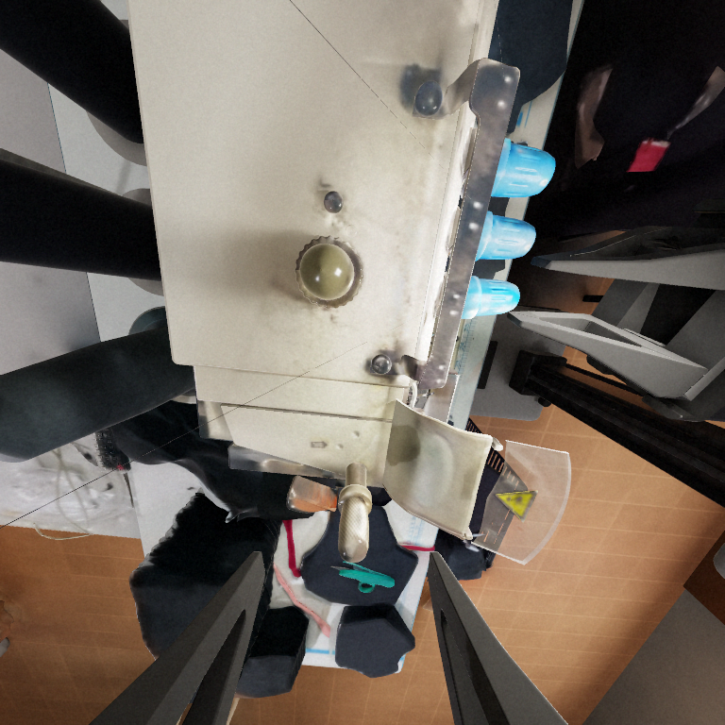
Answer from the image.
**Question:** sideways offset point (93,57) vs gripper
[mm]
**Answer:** 161 millimeters left

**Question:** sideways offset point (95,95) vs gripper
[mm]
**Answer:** 176 millimeters left

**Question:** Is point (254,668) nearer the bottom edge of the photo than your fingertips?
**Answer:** yes

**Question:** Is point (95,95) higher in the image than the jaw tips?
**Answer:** yes

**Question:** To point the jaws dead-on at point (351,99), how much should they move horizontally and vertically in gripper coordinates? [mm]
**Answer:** 2 millimeters right; 168 millimeters up

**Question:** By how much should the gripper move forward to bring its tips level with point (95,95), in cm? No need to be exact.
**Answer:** 14 centimeters

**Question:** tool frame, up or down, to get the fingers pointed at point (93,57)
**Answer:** up

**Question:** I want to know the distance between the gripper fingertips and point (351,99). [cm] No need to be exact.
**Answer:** 17 centimeters

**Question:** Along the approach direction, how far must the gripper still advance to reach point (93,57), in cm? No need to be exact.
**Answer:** 13 centimeters

